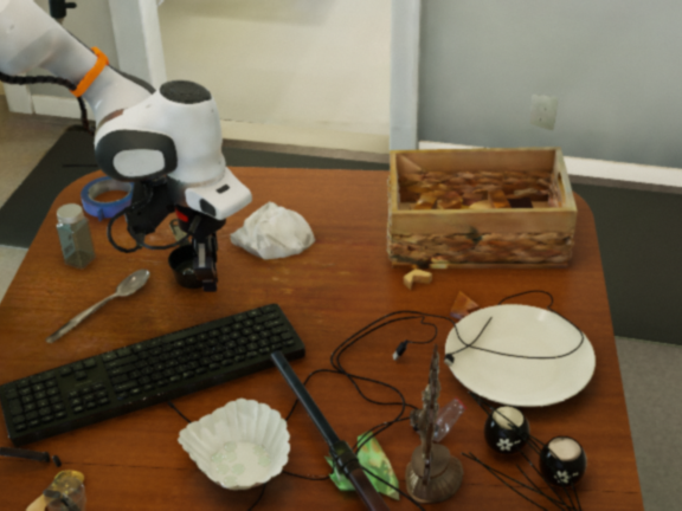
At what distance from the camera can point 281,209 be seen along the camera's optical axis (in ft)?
6.061

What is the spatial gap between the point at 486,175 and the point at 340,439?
24.55 inches

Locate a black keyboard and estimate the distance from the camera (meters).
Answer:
(77, 403), 1.527 meters

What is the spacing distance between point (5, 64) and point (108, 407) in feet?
1.675

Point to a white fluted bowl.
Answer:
(214, 429)

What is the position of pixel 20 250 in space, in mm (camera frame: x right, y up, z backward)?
(-958, 16, -3134)

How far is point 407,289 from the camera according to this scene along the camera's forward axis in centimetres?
175.0

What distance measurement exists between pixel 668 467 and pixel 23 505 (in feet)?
5.096

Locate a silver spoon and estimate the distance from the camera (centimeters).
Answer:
(123, 288), 176.5 centimeters

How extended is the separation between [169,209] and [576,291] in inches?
26.84

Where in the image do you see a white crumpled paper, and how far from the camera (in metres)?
(287, 232), 1.831 metres

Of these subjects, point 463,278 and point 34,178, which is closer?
point 463,278

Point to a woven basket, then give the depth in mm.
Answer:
(489, 231), 1737 mm

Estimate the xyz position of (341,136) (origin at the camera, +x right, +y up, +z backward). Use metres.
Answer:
(0.002, 0.408, -3.583)

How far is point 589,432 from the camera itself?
148.9 centimetres

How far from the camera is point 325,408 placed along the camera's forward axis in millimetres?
1540

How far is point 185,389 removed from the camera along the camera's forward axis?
1.556 m

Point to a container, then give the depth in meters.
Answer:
(79, 244), 1.785 meters

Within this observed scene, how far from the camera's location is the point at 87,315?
1.703 meters

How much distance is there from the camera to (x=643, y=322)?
109.59 inches

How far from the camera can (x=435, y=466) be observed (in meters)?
1.392

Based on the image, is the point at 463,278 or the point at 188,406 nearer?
the point at 188,406
